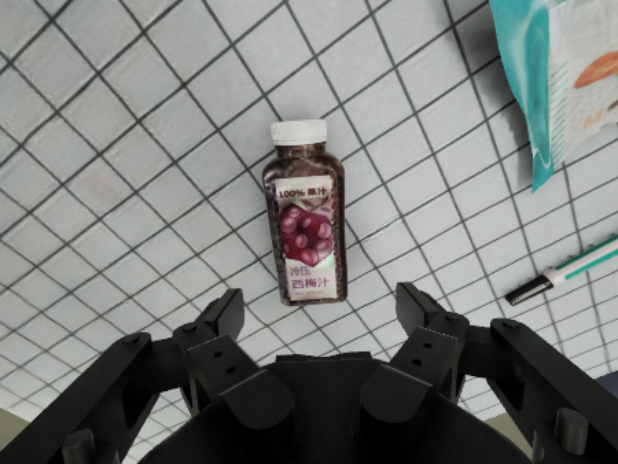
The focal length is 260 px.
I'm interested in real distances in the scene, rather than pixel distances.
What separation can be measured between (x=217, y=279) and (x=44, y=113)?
0.193 meters

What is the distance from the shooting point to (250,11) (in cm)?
18.2

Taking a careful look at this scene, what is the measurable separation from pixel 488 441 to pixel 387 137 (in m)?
0.206

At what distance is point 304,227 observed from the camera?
8.24 inches

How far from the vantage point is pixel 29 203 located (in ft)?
0.799

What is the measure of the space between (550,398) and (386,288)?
0.219m

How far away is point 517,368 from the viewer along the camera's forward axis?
0.294 ft

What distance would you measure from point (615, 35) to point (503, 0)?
0.076 metres

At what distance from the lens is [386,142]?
21.8 cm

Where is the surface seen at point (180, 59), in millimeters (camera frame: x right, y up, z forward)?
(-95, 127, 194)

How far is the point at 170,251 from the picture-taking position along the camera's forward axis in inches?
10.42

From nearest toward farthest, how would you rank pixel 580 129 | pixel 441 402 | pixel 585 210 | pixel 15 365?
pixel 441 402 → pixel 580 129 → pixel 585 210 → pixel 15 365

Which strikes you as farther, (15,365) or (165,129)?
(15,365)

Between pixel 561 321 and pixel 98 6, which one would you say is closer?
pixel 98 6

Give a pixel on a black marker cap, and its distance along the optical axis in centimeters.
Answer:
[514,295], 27.6 centimeters

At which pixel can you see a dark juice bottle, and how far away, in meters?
(309,188), 0.195 meters

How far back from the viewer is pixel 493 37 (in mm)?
187

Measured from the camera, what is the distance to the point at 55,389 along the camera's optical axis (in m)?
0.350

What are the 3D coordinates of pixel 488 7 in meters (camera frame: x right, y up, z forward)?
(0.128, 0.161, 0.179)
